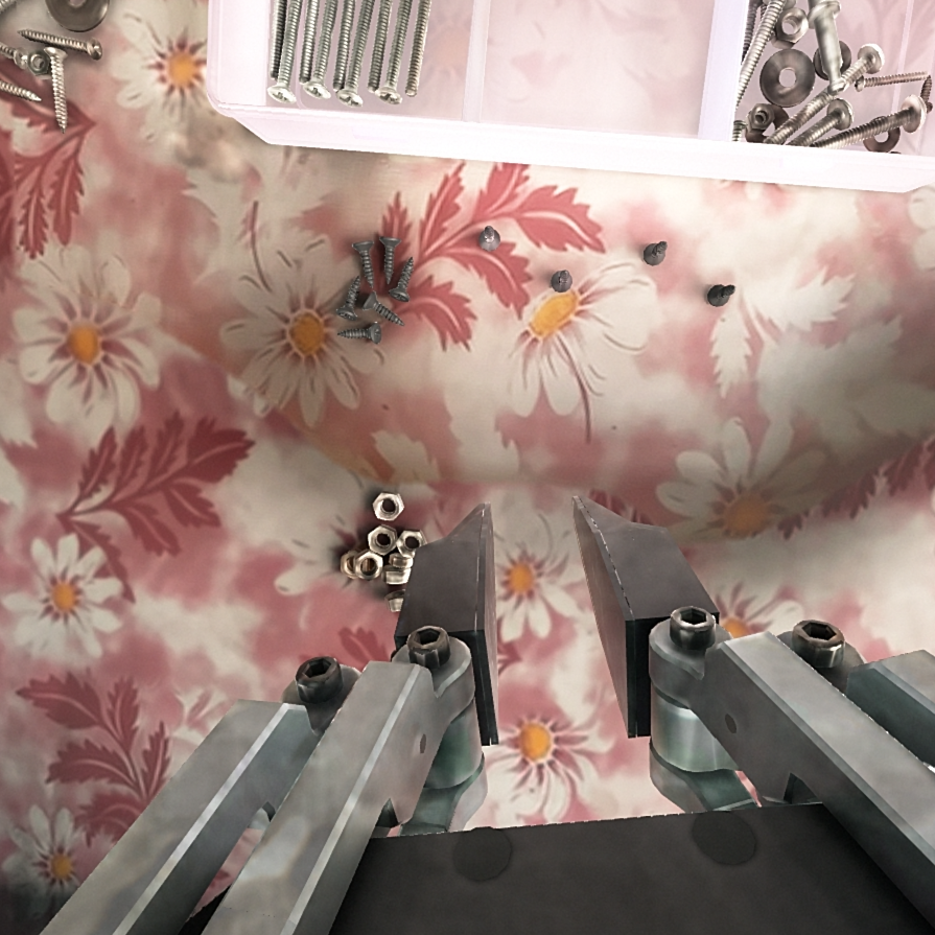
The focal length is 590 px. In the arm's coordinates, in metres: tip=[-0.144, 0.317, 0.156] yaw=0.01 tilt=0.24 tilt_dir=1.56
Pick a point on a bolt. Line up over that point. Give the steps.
Bolt: pixel (359, 42)
Where the gripper would land: (519, 468)
Error right in the image ≈ -0.043 m
Error up in the image ≈ 0.154 m
Image right, in the arm's axes = (cos(yaw), sin(yaw)) = (cos(0.01), sin(0.01)) = (1.000, 0.010)
Image up, in the arm's axes = (-sin(yaw), cos(yaw)) = (-0.010, 1.000)
Move = error right * image right + error up * image up = -0.043 * (1.000, 0.010) + 0.154 * (-0.010, 1.000) = (-0.045, 0.154) m
New position = tip + move = (-0.144, 0.317) + (-0.045, 0.154) = (-0.189, 0.471) m
Length of the move = sqrt((-0.045)^2 + 0.154^2) = 0.160 m
Lined up before moving (within 0.02 m)? 0.160 >= 0.02, so no
